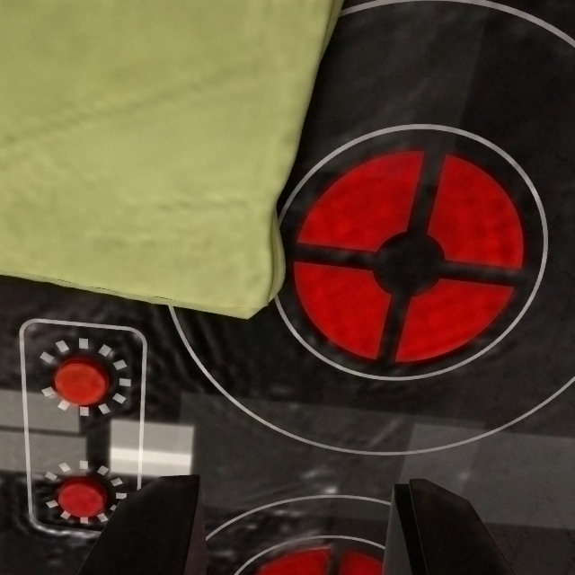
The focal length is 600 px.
### Which way is the spot at <490, 479>, left or right of the gripper jaws? Answer in a sentence.
To line up with the spot at <490, 479>, the gripper must shift right.

### Does the TCP fall short of the spot at <490, 479> after 3 cm along its heading?
Yes

### How far up or down in the gripper frame must the TCP shift to be aligned with the spot at <296, 534>? Answer in a sentence.
In the wrist camera image, the vertical offset of the spot at <296, 534> from the gripper's pointing line is 5.6 cm down.

### how should the end effector move to reach the spot at <126, 220>, relative to itself
Answer in a sentence.
The displacement from the fingertips to the spot at <126, 220> in the end-effector frame is 3.3 cm left, 3.9 cm up and 4.0 cm forward.

### Measure the sideways offset of the spot at <296, 534> from the jaws. Answer in a sentence.
The off-center distance of the spot at <296, 534> from the gripper centerline is 0.2 cm right.

